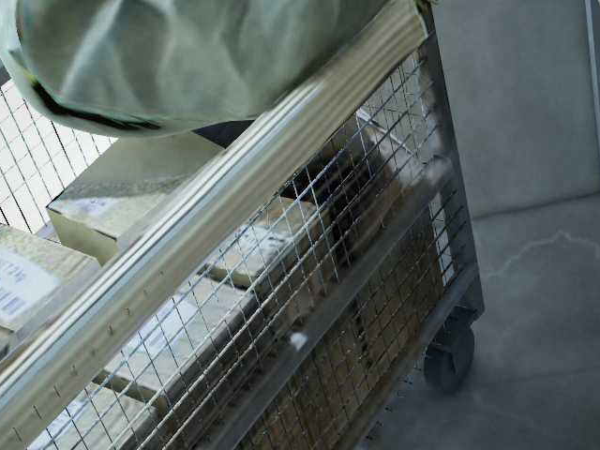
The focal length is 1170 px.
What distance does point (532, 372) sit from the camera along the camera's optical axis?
1711 mm

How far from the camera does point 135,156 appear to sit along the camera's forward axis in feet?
4.904

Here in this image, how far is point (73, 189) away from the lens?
4.867 ft

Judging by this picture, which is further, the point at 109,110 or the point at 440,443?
the point at 440,443

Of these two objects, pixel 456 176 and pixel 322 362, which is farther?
pixel 456 176

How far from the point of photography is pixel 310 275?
1311 millimetres

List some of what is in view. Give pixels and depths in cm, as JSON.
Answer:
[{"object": "grey wire mesh rack", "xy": [239, 189], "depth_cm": 117.0}]

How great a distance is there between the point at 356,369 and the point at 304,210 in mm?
265

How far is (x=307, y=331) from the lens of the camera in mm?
1321

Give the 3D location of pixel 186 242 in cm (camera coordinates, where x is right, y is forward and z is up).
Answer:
(-10.9, 112.3, -1.7)

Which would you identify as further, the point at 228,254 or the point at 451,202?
the point at 451,202

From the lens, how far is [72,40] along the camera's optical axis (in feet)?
4.257

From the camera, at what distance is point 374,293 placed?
1426mm

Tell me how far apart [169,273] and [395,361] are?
500 mm

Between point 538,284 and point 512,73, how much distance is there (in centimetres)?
33.6

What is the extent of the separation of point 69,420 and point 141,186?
47.5 centimetres

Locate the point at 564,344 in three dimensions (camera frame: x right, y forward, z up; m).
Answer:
(0.390, 1.738, -0.176)

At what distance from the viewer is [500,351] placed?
1.757m
